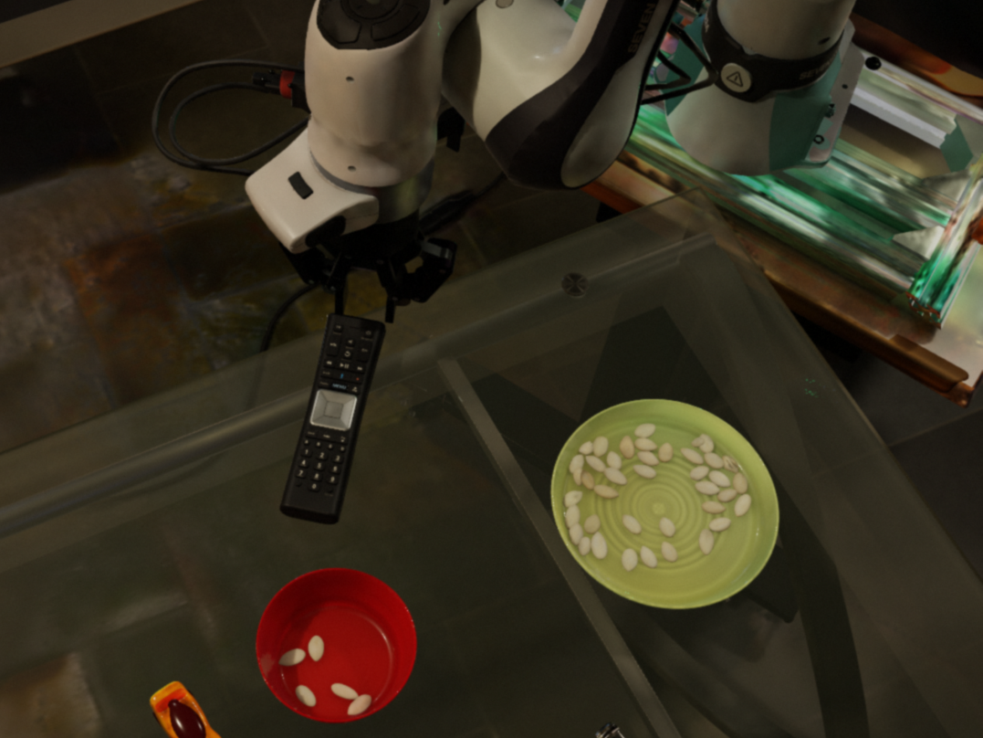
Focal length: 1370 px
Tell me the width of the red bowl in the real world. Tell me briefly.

The red bowl is approximately 4.6 inches in width.

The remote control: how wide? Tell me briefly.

The width of the remote control is 1.8 inches.

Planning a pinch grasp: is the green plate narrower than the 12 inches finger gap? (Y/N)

Y

